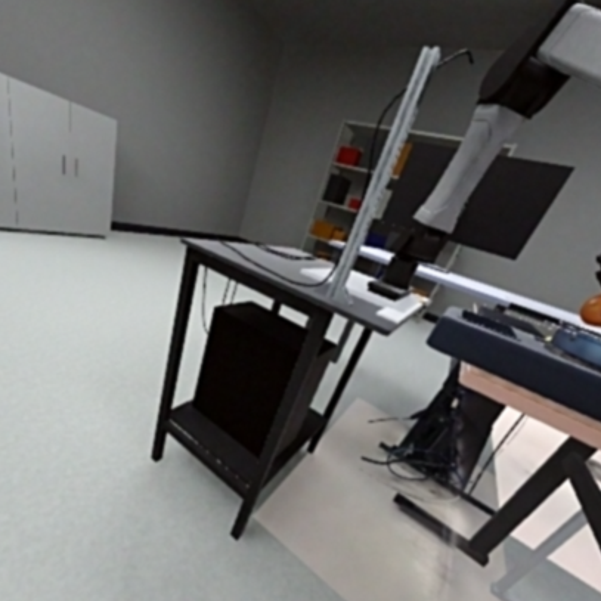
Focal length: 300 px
Could you estimate how far pixel 284,338 is from the camera, in cm? No need to be exact.
Answer: 73 cm
Could you estimate how far pixel 139,307 is from the camera, in cm? No need to be exact.
Answer: 177 cm
Could you estimate how far pixel 163,396 is from the camera, in cm? No need to be exact.
Answer: 75 cm
Could you estimate how far pixel 95,591 is from the camera, in cm? No need to be exact.
Answer: 46 cm
Could you estimate how far pixel 182,452 is from the camera, in cm? No need to be exact.
Answer: 87 cm
Could you estimate how far pixel 282,423 is from the camera, in cm? No need to be exact.
Answer: 59 cm
